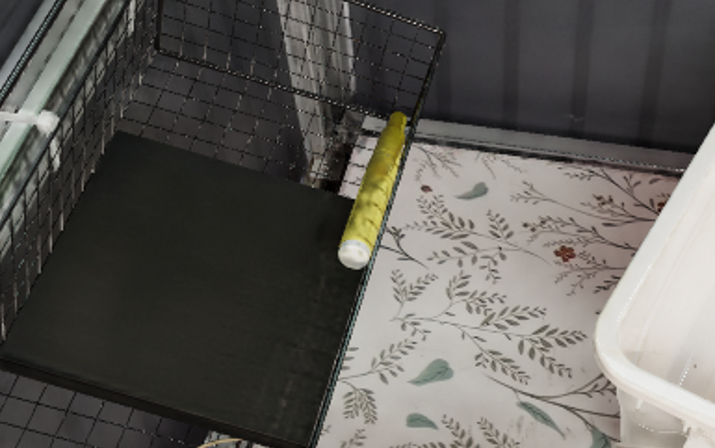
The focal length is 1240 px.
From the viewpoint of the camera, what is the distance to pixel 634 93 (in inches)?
38.69

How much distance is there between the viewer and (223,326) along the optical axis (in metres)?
0.574

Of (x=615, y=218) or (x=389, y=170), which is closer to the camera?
(x=389, y=170)

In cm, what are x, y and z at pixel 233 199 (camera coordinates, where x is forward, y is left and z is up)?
(61.7, 6.1, 1.2)

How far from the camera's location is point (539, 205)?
968 mm

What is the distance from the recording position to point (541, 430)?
2.783 ft

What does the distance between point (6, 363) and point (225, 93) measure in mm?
345

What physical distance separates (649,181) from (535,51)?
0.137 metres

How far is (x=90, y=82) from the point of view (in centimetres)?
58.1

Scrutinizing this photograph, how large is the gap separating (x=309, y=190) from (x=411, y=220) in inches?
13.77

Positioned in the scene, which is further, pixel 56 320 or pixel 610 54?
pixel 610 54

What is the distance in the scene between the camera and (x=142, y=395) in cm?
54.9

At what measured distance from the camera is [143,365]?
21.93 inches

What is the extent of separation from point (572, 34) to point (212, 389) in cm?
50.6

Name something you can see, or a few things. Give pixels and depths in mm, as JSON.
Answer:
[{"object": "black rectangular slab", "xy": [207, 307], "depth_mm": 579}, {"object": "yellow cylinder", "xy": [389, 147], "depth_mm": 641}, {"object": "black wire basket", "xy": [416, 23], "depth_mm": 614}]

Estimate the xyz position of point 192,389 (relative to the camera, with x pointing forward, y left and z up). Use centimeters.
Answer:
(55.3, 7.2, -7.2)

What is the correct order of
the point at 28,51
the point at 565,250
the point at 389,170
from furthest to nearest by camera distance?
1. the point at 565,250
2. the point at 389,170
3. the point at 28,51

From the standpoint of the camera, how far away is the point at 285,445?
1.799ft
